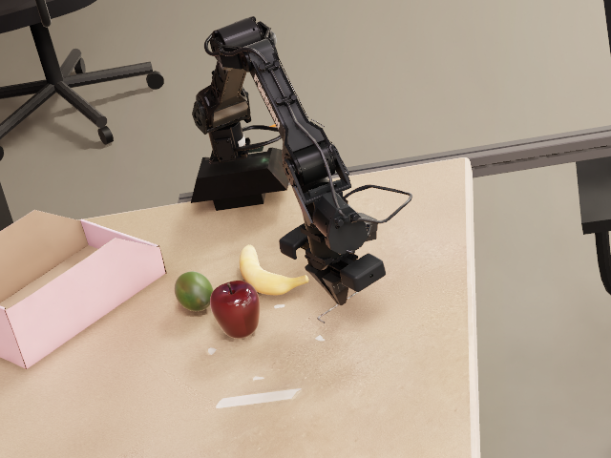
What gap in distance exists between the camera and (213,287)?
2923mm

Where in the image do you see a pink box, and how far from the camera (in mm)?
[64,277], 2832 mm

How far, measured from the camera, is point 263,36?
2.754 meters

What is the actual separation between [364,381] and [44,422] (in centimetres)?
48.2

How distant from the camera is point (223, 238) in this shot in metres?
3.055

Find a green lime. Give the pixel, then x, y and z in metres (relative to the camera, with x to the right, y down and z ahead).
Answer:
(193, 285), at (-0.175, 0.088, 2.834)

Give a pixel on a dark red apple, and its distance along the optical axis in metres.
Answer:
(235, 296), 2.731 metres

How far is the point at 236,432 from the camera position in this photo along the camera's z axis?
256.9cm

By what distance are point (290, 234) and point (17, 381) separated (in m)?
0.480

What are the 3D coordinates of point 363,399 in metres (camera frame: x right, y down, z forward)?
(0.082, 0.241, 2.574)

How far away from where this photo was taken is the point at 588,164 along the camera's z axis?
352.6cm

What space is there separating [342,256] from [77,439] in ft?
1.543

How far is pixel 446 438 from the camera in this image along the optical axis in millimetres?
2456

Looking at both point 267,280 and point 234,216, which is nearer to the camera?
point 267,280

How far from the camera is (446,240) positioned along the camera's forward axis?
9.501 ft

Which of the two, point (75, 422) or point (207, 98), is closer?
point (75, 422)

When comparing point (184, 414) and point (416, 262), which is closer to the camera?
point (184, 414)

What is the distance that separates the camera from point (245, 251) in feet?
9.624

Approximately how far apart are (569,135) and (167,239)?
2.328 feet

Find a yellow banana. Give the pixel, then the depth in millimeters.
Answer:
[278, 281], 2842 millimeters

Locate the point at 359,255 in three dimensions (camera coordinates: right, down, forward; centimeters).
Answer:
(8.6, 4.2, 291.4)
